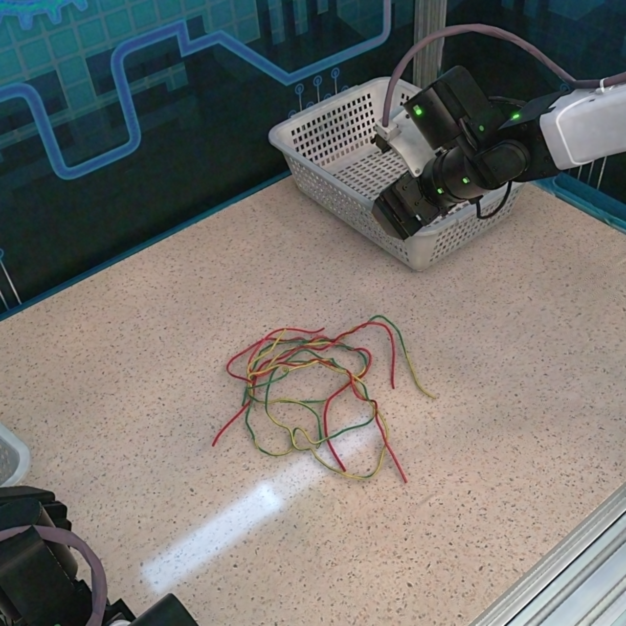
distance from camera to the white basket at 423,247 = 39.0 inches
depth reading for the spot at pixel 300,512 = 31.3 inches
the spot at pixel 579,219 depth (from camera) = 43.7 inches
closer: the spot at pixel 238,339 or the spot at pixel 105,530 = the spot at pixel 105,530
